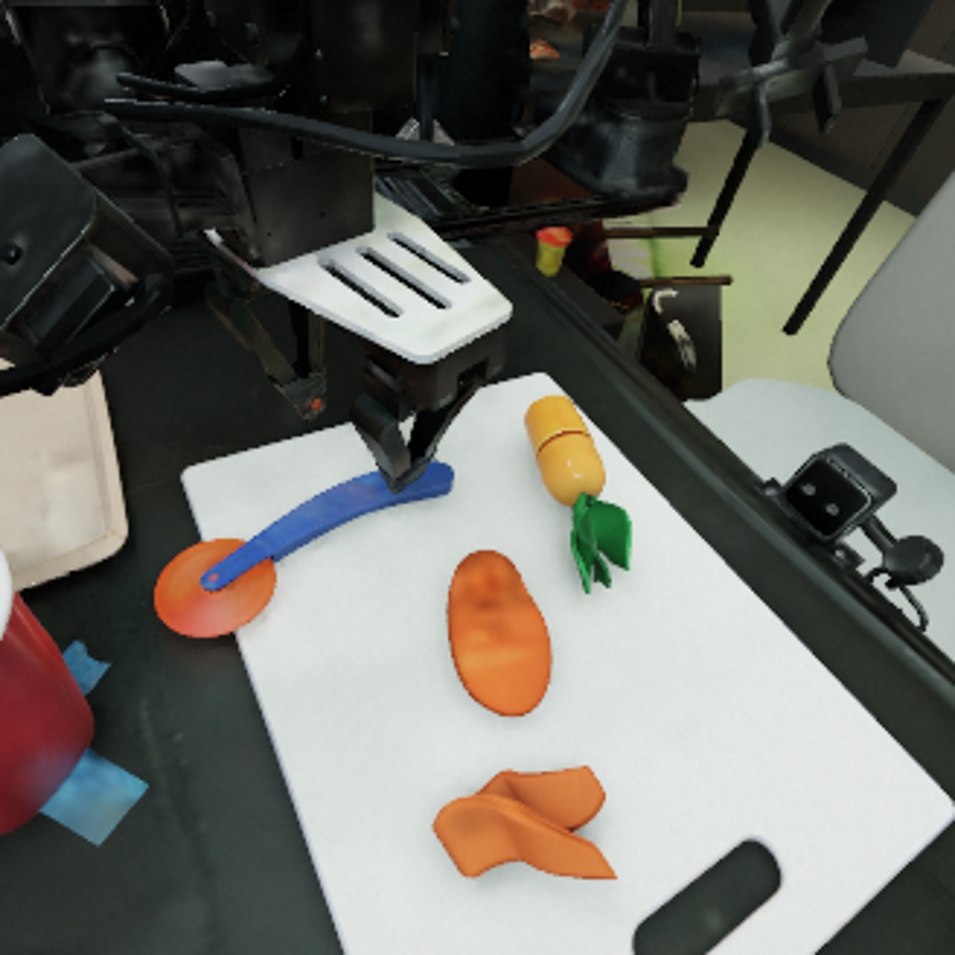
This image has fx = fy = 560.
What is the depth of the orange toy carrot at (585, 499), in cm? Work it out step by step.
Actual size ≈ 8.1 cm
Endpoints: (562, 437), (609, 561)
Apparent size = √((609 − 562)² + (561 − 437)²) = 133 px
Distance from the camera = focal length × actual size / apparent size = 560 × 8.1 / 133 = 34.1 cm
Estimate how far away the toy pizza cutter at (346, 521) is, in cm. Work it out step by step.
Actual size ≈ 18.0 cm
Endpoints: (160, 615), (453, 468)
Apparent size = √((453 − 160)² + (615 − 468)²) = 328 px
Distance from the camera = focal length × actual size / apparent size = 560 × 18.0 / 328 = 30.7 cm
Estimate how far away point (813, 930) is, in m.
0.234
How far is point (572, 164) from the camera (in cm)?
66.8
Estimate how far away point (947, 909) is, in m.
0.249
